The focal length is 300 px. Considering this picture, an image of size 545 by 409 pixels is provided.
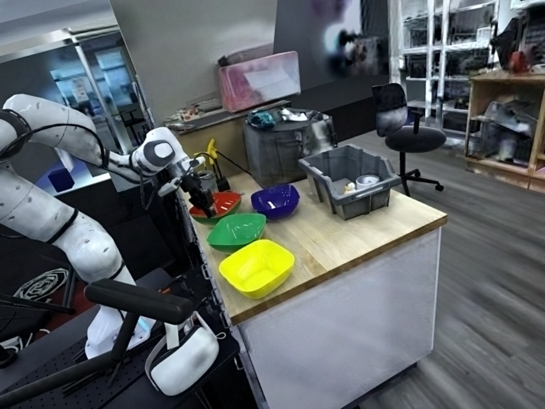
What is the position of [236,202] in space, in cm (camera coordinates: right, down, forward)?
(-15.2, -0.8, 126.7)

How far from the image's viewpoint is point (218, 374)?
5.437 ft

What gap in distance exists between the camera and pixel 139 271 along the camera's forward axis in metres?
2.552

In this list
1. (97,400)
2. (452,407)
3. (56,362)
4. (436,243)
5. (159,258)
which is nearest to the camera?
(97,400)

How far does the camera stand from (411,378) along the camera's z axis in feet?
4.709

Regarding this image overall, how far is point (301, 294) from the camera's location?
955 millimetres

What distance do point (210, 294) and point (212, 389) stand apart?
1.028 meters

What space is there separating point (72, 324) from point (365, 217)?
1.159 m

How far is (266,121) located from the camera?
4.870 feet

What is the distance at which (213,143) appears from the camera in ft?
5.402

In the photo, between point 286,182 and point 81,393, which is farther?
point 286,182

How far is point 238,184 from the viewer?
1.667m

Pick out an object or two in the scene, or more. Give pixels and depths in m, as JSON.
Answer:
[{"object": "yellow bowl", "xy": [256, 260], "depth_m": 0.990}, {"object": "pink storage tub", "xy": [275, 80], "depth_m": 1.720}, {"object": "teal cloth", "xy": [261, 119], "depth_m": 1.481}, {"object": "green bowl", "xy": [238, 227], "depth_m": 1.187}, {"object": "headset", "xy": [188, 361], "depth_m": 0.779}, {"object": "dark blue bowl", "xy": [285, 200], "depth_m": 1.339}]

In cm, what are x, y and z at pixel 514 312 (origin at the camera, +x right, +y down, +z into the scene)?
(130.8, 58.3, 162.3)

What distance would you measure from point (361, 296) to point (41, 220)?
38.57 inches

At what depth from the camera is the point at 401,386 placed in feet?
4.643

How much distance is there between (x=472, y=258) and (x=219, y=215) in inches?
70.65

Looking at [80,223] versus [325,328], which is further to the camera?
[325,328]
